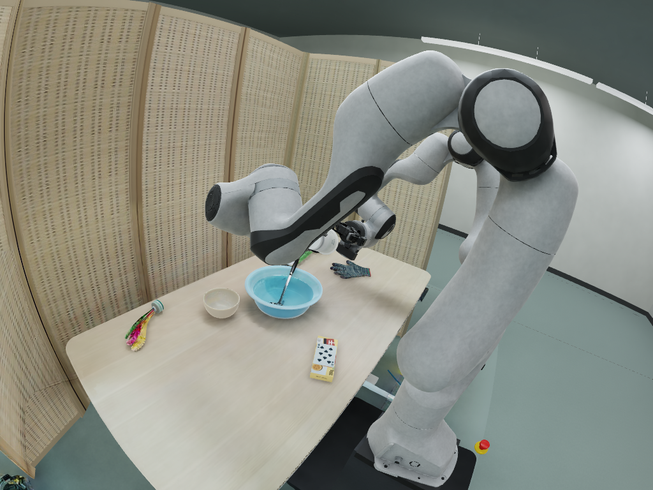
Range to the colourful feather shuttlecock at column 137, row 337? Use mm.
690
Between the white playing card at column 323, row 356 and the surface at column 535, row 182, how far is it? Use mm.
676
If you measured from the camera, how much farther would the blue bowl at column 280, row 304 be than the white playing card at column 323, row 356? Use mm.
142
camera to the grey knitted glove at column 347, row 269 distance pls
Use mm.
1296
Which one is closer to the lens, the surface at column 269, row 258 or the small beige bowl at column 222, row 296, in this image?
surface at column 269, row 258
